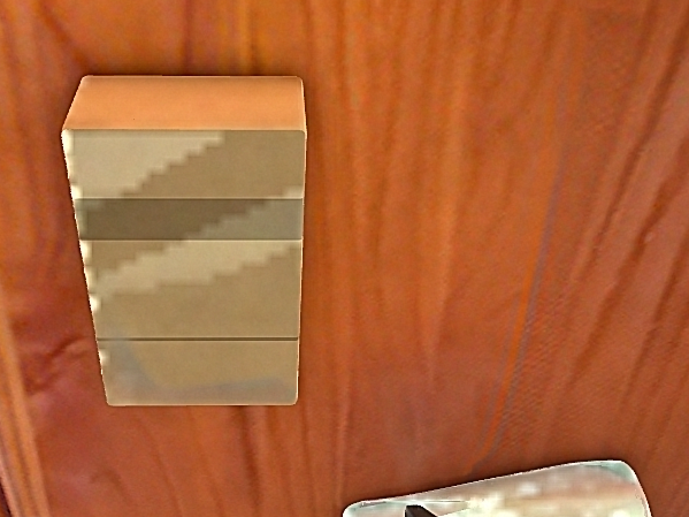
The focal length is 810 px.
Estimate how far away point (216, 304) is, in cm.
19.8
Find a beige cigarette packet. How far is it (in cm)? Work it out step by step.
Pixel: (189, 319)
Endpoints: (79, 240), (302, 240)
Size in pixels = 302 − 79 = 223 px
Actual size ≈ 5.1 cm
Distance from the camera = focal length × actual size / size in pixels = 810 × 5.1 / 223 = 18.5 cm
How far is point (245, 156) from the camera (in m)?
0.173
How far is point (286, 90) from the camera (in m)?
0.184
